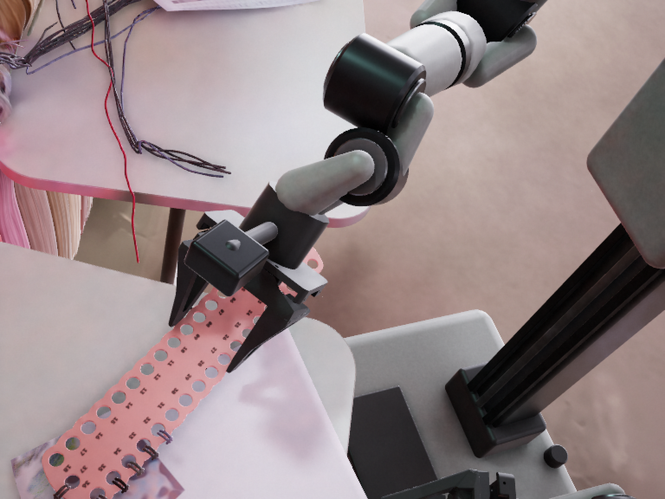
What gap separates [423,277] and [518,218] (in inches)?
14.71

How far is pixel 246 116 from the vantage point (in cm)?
84.0

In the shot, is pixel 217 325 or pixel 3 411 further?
pixel 217 325

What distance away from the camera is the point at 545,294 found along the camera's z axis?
2.01 m

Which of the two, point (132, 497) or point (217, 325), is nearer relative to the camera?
point (132, 497)

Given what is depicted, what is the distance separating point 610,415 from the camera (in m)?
1.85

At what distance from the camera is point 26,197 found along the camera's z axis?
877mm

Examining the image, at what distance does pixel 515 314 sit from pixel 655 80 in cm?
119.0

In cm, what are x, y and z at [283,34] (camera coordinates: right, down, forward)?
(-5.8, -25.6, 92.8)

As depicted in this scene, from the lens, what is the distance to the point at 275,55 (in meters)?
0.91

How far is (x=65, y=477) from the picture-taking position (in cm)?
56.1

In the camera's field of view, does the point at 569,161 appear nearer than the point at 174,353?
No

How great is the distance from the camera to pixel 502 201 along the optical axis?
2.15 meters

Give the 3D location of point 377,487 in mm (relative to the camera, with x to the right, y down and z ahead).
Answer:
(82, 428, 1404)

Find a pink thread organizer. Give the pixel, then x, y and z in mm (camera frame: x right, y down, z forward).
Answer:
(90, 456), at (-178, 152, 573)

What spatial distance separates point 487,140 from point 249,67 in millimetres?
1497

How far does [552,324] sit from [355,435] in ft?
1.43

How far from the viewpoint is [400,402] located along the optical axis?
1.51 meters
